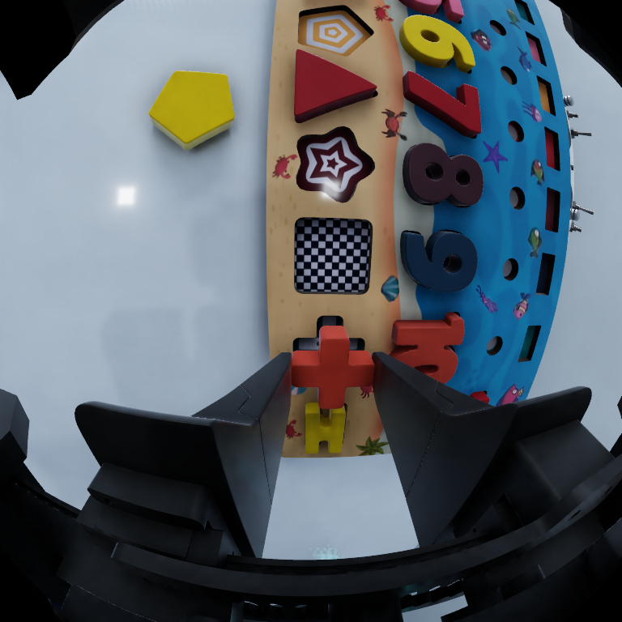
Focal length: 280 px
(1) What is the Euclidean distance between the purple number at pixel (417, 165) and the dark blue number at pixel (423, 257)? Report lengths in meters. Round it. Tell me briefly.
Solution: Approximately 0.04 meters.
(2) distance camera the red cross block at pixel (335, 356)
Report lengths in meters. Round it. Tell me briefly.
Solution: About 0.10 meters.
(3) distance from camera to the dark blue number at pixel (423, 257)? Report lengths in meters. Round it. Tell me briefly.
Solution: Close to 0.11 meters.
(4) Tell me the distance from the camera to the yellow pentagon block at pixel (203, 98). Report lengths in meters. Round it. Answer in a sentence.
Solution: The depth is 0.08 meters.
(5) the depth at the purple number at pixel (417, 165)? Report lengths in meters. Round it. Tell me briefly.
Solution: Estimated at 0.10 meters.
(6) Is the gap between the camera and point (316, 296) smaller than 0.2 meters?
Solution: yep
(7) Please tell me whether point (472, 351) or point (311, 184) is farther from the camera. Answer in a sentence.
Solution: Point (472, 351) is farther.
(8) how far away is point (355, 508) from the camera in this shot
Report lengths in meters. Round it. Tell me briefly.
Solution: Approximately 0.24 meters.
